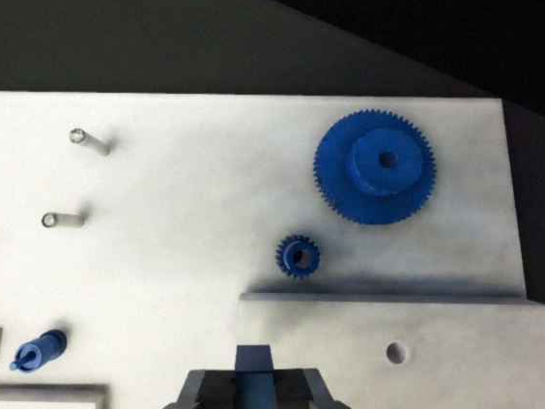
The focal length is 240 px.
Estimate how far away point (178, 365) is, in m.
0.123
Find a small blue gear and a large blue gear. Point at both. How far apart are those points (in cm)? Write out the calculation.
Small blue gear: at (311, 253), depth ≈ 11.0 cm
Large blue gear: at (393, 160), depth ≈ 11.9 cm
Gap in the image plane ≈ 6.1 cm
Depth gap = 11.9 − 11.0 = 0.9 cm
Distance = √(gap in the image plane² + depth gap²) = √(6.1² + 0.9²) = 6.2 cm
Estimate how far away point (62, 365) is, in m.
0.124
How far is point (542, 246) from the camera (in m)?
0.137
